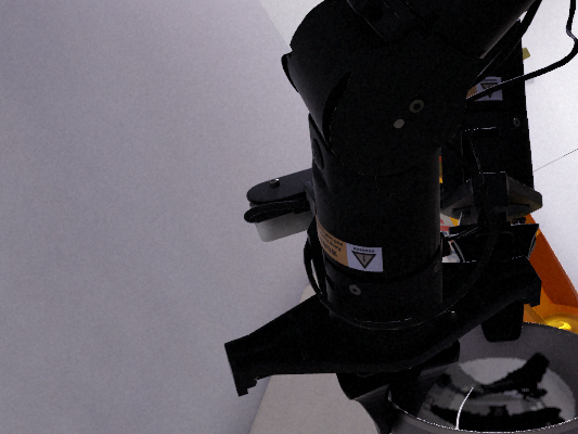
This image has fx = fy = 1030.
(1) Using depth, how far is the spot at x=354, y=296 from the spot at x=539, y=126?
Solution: approximately 119.7cm
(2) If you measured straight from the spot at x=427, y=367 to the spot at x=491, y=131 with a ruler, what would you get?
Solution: approximately 19.3cm
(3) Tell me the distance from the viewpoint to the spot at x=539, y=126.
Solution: approximately 160.1cm
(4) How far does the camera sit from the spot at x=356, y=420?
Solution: approximately 108.0cm
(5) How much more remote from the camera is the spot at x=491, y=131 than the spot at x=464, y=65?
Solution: approximately 24.8cm
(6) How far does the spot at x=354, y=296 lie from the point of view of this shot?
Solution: approximately 47.6cm
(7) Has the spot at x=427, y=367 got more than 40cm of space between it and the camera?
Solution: yep
